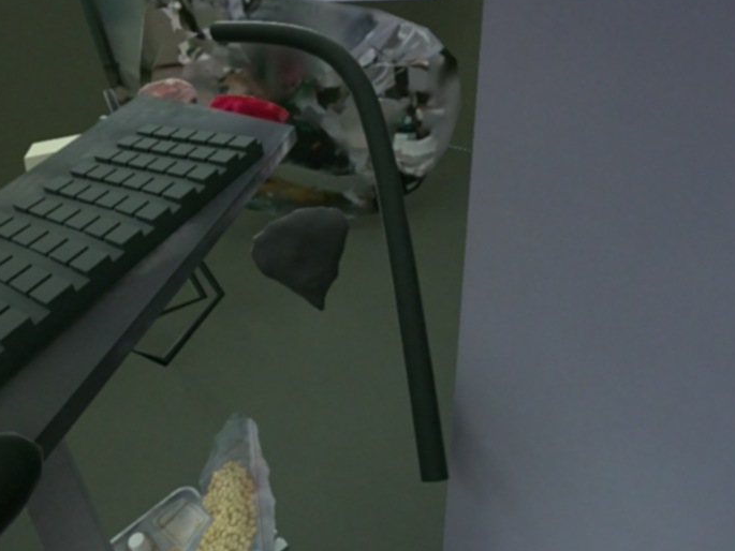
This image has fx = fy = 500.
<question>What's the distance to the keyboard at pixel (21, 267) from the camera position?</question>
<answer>259 mm</answer>
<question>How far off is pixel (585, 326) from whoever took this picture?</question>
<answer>123 mm</answer>
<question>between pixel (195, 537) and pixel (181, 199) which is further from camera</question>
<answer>Pixel (195, 537)</answer>
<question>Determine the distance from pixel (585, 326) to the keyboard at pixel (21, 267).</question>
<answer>273 mm</answer>
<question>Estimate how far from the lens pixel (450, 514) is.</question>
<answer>213 mm</answer>
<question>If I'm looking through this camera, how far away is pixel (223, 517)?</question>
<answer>464 mm</answer>
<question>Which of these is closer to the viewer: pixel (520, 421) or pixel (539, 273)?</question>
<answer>Pixel (539, 273)</answer>
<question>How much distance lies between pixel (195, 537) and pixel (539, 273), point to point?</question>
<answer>469 mm</answer>
